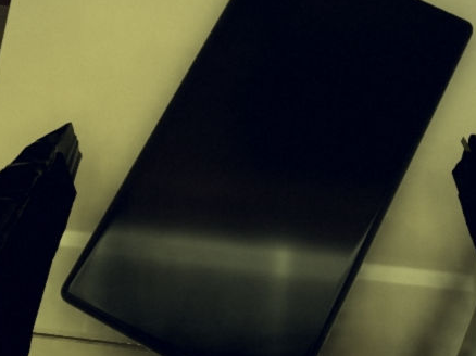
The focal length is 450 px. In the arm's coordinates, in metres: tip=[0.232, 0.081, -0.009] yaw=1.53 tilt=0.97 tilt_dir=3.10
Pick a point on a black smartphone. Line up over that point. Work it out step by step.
Black smartphone: pixel (301, 74)
Spot straight below the gripper: (260, 154)
Offset right in the image ~ 0.013 m
Offset up in the image ~ 0.026 m
Image right, in the arm's axes = (cos(yaw), sin(yaw)) = (cos(1.53), sin(1.53)) = (0.041, 0.999)
Image up, in the arm's axes = (-sin(yaw), cos(yaw)) = (-0.999, 0.041)
Move = offset right * image right + offset up * image up = 0.013 * (0.041, 0.999) + 0.026 * (-0.999, 0.041) = (-0.025, 0.014) m
Target = tip + move = (0.232, 0.081) + (-0.025, 0.014) = (0.207, 0.095) m
Distance to move = sqrt((-0.025)**2 + 0.014**2) = 0.029 m
Already lined up (within 0.02 m)? 0.029 >= 0.02, so no
